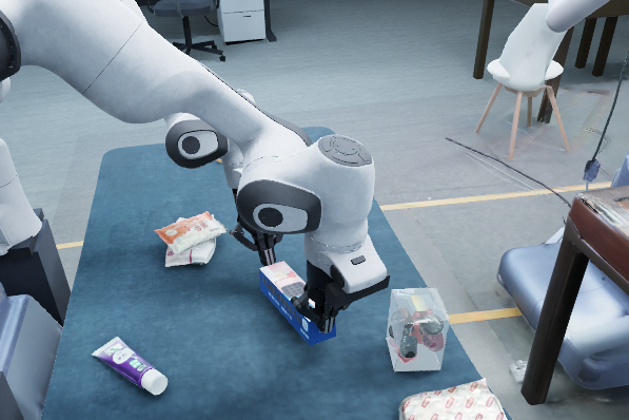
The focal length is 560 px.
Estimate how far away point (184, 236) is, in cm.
120.4
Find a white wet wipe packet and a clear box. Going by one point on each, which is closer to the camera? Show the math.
White wet wipe packet: at (196, 256), depth ≈ 118.8 cm
Clear box: at (409, 309), depth ≈ 89.8 cm
Comparison: 89.8 < 118.8
Closer to the camera: clear box
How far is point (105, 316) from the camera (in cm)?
107.3
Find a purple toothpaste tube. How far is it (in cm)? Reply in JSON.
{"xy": [110, 352], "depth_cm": 97.2}
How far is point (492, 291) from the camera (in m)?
2.21
